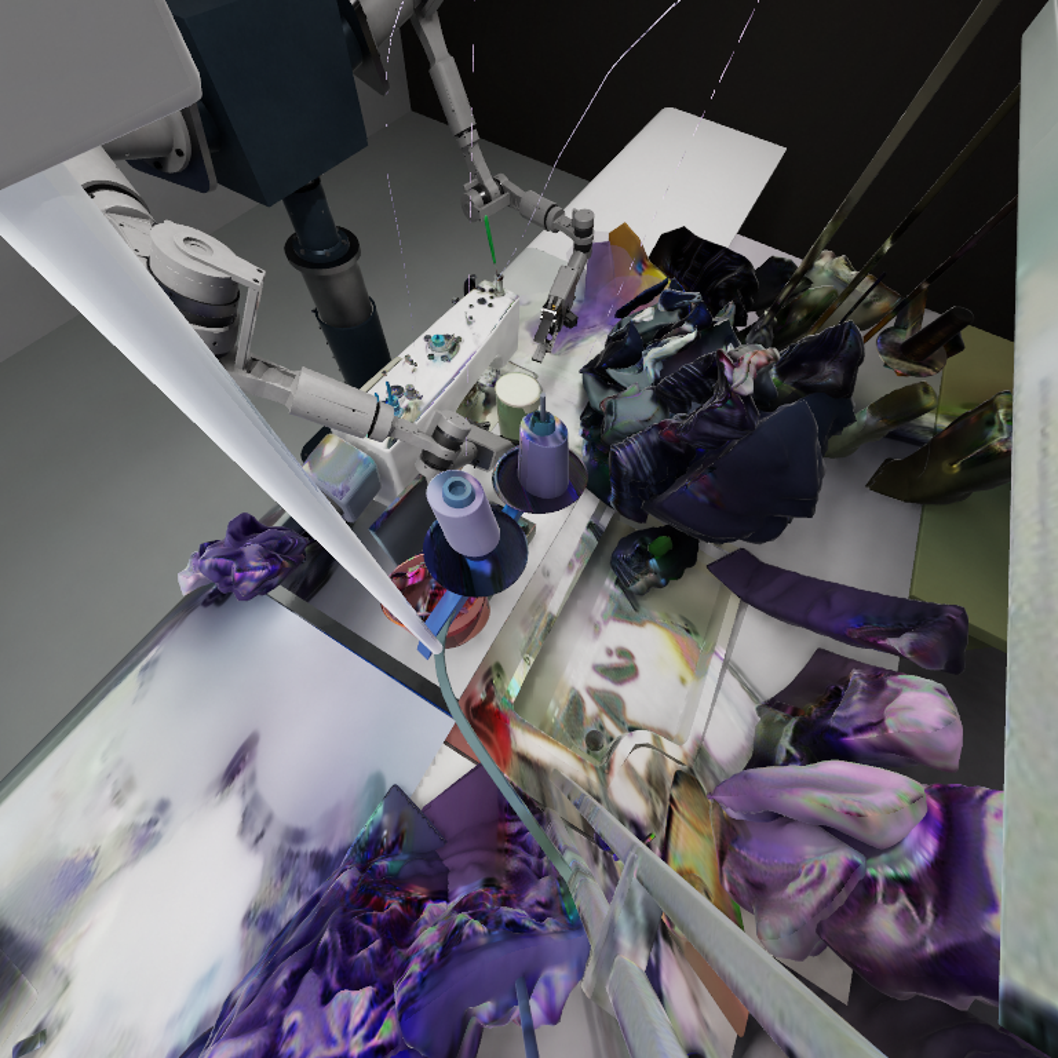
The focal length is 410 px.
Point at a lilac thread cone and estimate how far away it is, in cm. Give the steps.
Pixel: (535, 477)
Opposite edges: (517, 454), (568, 454)
Size in the image = 568 - 517 = 51 px
Actual size ≈ 6.8 cm
Distance from the camera = focal length · actual size / size in the image = 410 · 6.8 / 51 = 54.7 cm
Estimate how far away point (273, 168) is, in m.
0.694
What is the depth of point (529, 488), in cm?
56.7
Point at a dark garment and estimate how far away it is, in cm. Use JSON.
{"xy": [791, 416], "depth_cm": 62.9}
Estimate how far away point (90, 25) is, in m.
0.053
